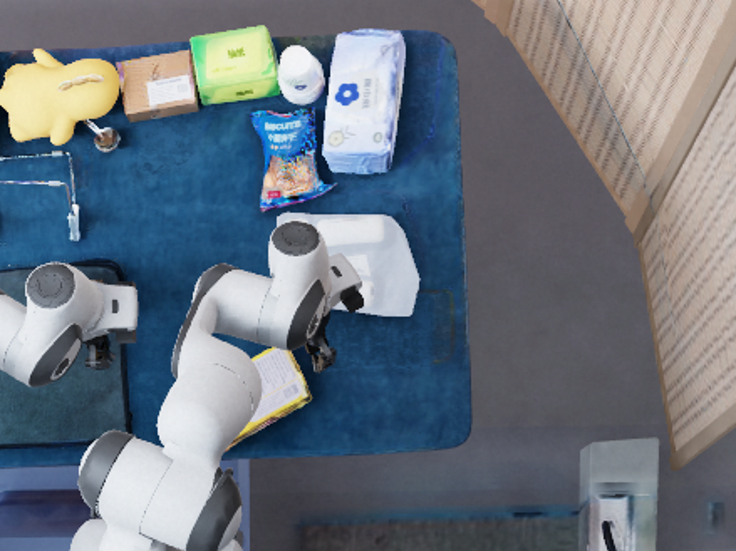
> What depth would a depth sensor at the camera report for the yellow plush toy @ x=42, y=87? No need to be exact.
3.1 meters
> Tell me the distance from the viewpoint to the brown cardboard box @ x=168, y=81. No need to be exact.
3.1 meters
> Find the distance between the blue snack bag @ x=290, y=161 and the yellow plush toy @ x=42, y=87. No need to be exact.
0.4 meters
> What's the distance from my viewpoint to the light blue tissue pack @ x=364, y=138? No need to be exact.
3.1 meters
> Does the blue snack bag @ x=290, y=161 fall at a range of less than 6 meters from the camera? True or false?
true
> Need the camera-distance difference: the green tissue pack @ x=240, y=71 minus the surface at x=188, y=466. No need to be exact.
0.7 meters
> Please report the distance between the lens and the surface at x=186, y=459. No need to be exact.
2.4 meters
